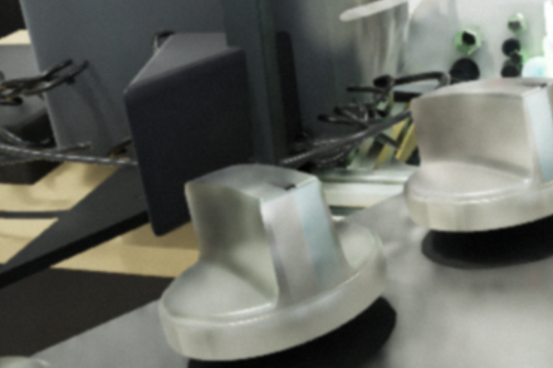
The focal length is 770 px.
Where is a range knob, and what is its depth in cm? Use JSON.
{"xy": [242, 309], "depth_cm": 15.7}
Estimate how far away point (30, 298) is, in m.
0.76
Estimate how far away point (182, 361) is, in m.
0.19
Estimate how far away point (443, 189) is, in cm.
20.0
